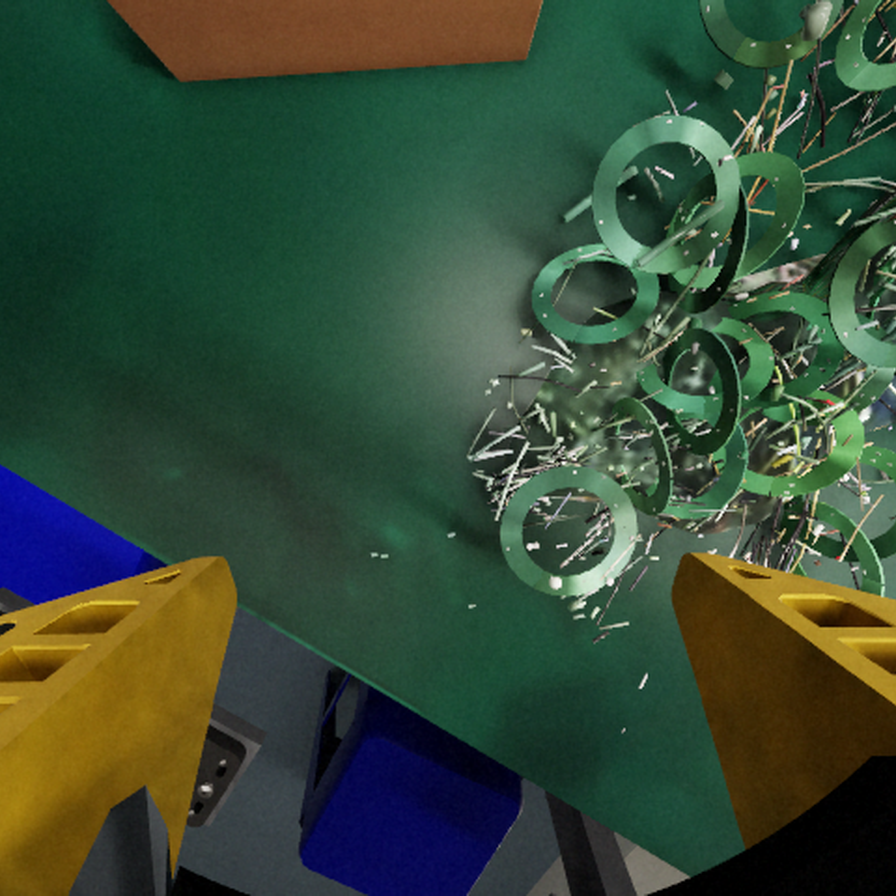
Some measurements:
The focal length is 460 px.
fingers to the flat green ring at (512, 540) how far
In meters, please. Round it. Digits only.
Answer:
0.14
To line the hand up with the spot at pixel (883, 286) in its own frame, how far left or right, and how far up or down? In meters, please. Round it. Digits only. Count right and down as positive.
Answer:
[0.23, -0.02]
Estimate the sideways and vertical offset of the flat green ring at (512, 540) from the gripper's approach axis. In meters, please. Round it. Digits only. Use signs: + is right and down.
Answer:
[0.03, 0.08]
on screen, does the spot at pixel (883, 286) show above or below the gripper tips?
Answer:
above
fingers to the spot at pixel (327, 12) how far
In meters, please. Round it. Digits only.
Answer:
0.27
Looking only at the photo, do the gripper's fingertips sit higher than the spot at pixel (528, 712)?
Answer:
yes
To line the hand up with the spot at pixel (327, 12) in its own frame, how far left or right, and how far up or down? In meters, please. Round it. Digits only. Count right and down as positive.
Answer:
[-0.06, -0.14]
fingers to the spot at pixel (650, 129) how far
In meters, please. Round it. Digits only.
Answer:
0.22
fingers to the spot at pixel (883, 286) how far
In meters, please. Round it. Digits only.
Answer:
0.30
